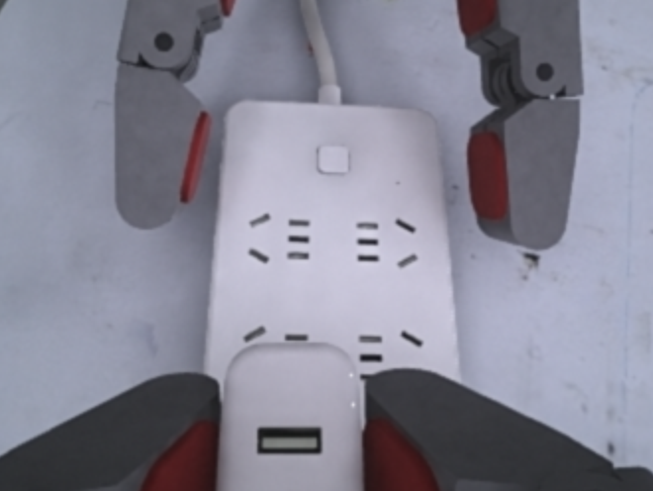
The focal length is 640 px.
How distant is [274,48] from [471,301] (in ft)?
0.483

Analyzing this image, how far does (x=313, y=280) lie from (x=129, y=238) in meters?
0.082

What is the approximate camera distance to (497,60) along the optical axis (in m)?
0.234

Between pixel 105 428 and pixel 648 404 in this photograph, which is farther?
pixel 648 404

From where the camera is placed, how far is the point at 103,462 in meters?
0.114

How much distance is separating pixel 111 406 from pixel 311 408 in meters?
0.041

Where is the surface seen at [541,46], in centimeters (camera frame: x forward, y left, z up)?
(20.7, -7.0, 6.5)

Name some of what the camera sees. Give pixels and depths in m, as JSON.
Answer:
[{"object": "white wall charger", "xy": [264, 468], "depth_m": 0.128}]

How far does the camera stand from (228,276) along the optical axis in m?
0.225

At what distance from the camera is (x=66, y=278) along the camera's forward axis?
0.250 m

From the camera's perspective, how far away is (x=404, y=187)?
0.244 meters

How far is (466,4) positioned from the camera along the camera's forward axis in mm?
226

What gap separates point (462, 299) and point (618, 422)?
7.2cm

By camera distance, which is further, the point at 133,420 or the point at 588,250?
the point at 588,250

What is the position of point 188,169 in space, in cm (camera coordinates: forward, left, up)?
(20.2, 4.4, 2.4)

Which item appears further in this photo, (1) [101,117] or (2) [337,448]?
(1) [101,117]

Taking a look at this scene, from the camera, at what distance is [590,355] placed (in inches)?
10.16

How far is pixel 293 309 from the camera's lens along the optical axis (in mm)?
223
